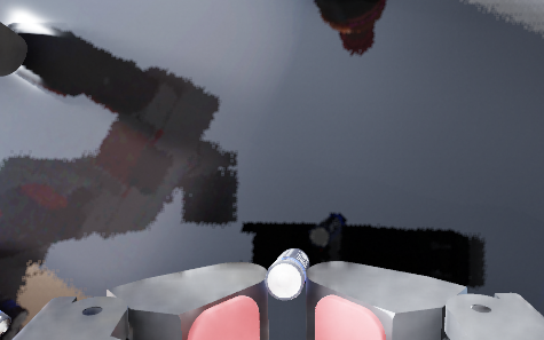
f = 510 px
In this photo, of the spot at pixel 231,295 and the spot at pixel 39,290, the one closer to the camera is the spot at pixel 231,295.
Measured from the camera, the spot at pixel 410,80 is 25.5 cm away.
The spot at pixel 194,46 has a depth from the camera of 28.1 cm.
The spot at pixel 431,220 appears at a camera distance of 25.3 cm.
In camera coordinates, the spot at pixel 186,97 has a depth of 28.2 cm.
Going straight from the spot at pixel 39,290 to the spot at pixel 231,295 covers 17.9 cm.
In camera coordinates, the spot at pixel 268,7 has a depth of 27.1 cm.
